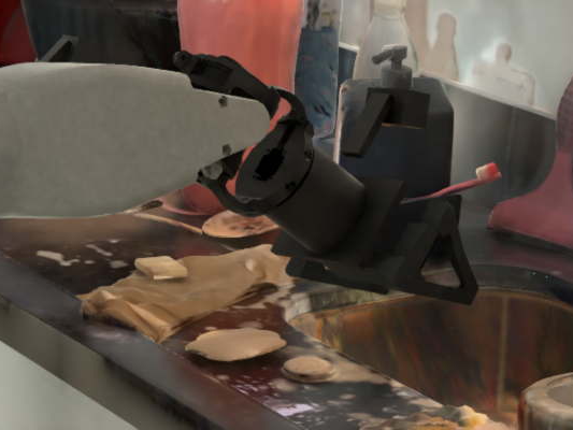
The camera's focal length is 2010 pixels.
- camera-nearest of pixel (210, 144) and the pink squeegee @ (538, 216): pixel (210, 144)
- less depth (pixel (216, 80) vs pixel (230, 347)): pixel (216, 80)
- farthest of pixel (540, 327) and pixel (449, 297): pixel (540, 327)
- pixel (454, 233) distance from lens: 1.34 meters
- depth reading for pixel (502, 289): 1.87 meters
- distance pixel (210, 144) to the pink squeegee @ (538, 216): 0.76 meters
